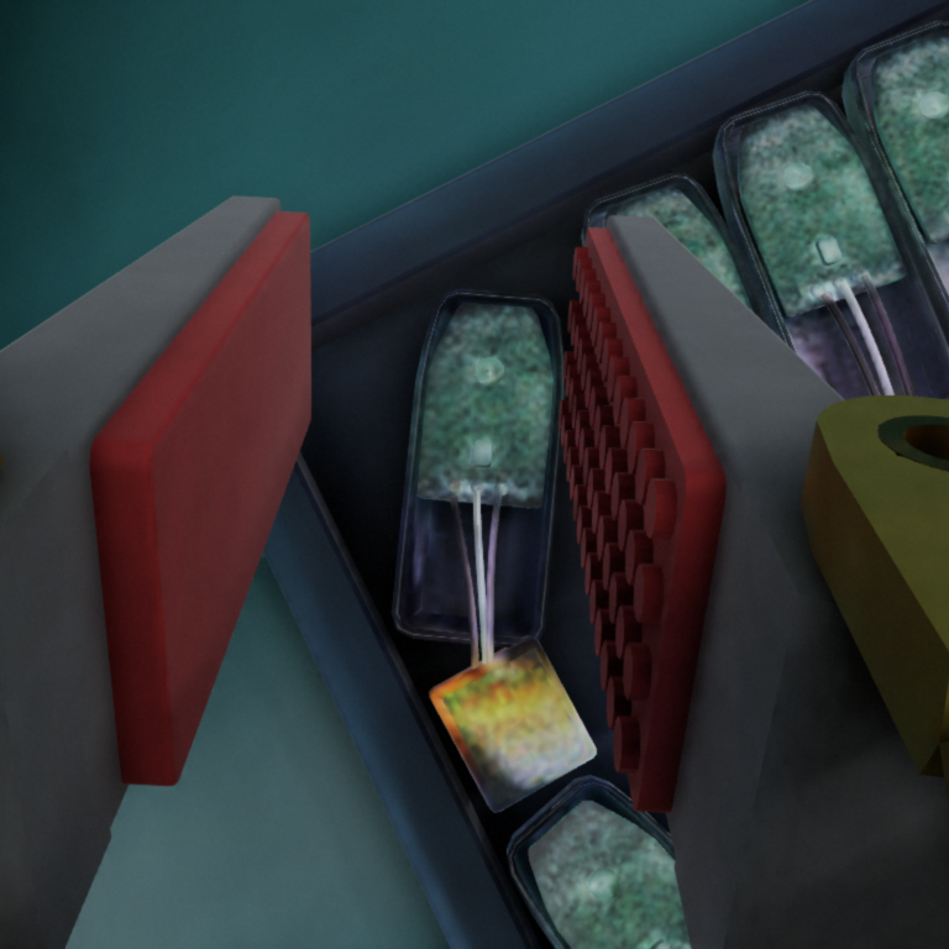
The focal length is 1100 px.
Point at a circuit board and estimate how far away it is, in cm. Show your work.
Location: (467, 391)
Edges: (462, 289), (504, 809)
Size in pixels = sqrt((504 - 462)**2 + (809 - 289)**2) = 522 px
Actual size ~ 6.7 cm
Depth = focal length * actual size / size in pixels = 1100 * 6.7 / 522 = 14.1 cm
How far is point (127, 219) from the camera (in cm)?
16.9
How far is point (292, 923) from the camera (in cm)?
15.5
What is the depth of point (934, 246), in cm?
15.1
